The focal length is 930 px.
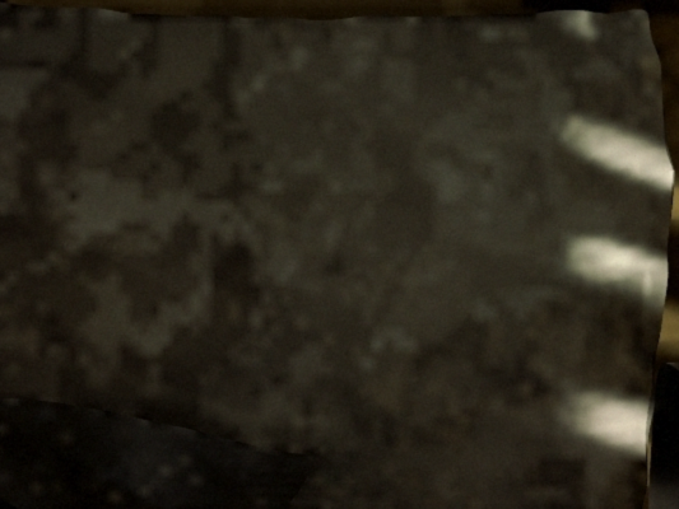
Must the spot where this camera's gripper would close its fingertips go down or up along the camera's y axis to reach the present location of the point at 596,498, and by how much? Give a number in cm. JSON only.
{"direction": "down", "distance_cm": 2.7}

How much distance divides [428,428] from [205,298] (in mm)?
52

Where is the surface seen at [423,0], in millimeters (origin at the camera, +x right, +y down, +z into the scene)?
(19, -59, 217)

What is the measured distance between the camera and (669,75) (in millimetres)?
214

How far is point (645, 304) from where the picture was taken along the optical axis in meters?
0.195

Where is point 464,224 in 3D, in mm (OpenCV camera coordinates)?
(26, -6, 197)

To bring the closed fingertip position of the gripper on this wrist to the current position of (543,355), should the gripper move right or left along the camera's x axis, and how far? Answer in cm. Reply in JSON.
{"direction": "right", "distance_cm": 4.7}

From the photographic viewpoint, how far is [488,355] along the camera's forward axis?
0.191 metres

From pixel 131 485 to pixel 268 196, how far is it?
0.212ft

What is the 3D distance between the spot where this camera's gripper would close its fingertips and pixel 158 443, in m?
0.068

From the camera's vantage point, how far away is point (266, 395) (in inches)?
7.38

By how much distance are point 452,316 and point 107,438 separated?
2.90 inches

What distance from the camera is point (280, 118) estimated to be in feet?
0.659

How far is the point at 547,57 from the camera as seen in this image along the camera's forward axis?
0.680ft

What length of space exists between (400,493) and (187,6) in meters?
0.119

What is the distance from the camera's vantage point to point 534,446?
0.188 meters

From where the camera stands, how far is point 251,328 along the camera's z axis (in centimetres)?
19.0

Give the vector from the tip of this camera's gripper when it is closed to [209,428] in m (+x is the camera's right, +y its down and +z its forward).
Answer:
(-0.021, 0.014, 0.060)

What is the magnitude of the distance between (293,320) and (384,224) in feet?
0.091

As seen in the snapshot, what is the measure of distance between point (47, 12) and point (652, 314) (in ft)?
0.478

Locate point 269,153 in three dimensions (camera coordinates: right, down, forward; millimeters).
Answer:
(-15, -22, 199)

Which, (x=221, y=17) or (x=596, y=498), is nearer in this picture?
(x=596, y=498)

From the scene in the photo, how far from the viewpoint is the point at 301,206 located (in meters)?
0.196

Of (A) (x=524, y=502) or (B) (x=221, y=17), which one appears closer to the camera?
(A) (x=524, y=502)
